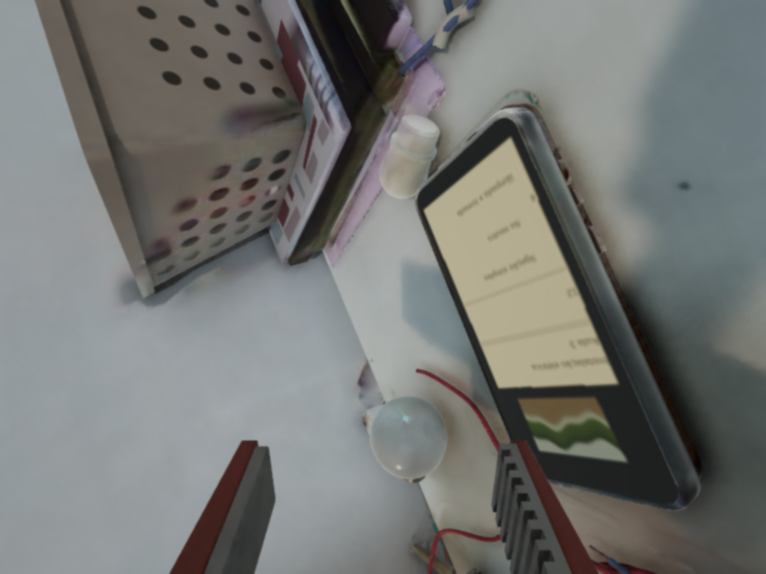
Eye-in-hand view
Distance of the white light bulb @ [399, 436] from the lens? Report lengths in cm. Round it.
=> Estimated at 27 cm.
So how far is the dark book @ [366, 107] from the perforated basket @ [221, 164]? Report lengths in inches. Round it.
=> My estimate is 4 in.
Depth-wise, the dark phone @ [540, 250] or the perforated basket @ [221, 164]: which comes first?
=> The dark phone sits closer.
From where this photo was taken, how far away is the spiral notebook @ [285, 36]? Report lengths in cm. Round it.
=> About 24 cm from the camera.
